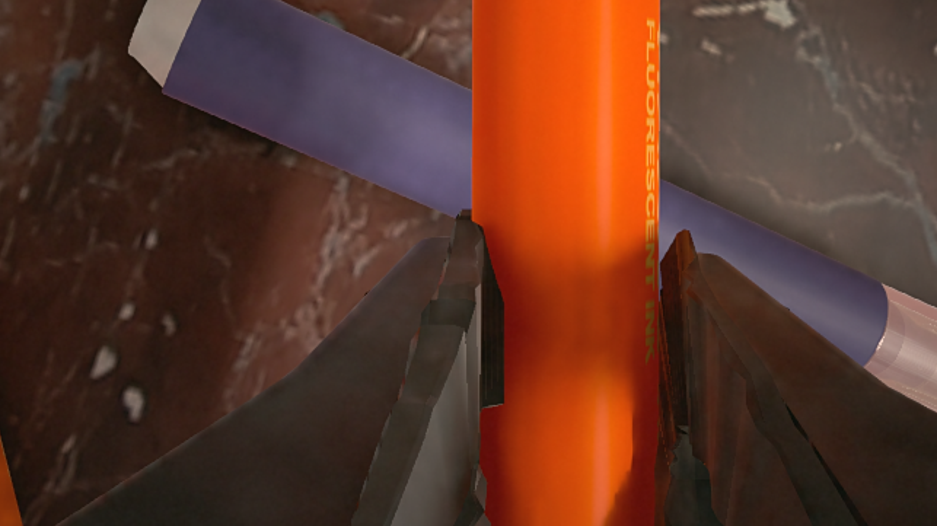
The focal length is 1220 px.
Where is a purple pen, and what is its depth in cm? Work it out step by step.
Location: (347, 79)
Endpoints: (290, 148), (341, 29)
Span in pixels = √((341 - 290)² + (148 - 29)²) = 129 px
Actual span ≈ 1.5 cm
Distance = focal length · actual span / span in pixels = 1220 · 1.5 / 129 = 14.2 cm
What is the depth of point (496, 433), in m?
0.093
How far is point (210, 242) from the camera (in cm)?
15.0
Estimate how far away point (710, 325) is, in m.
0.073
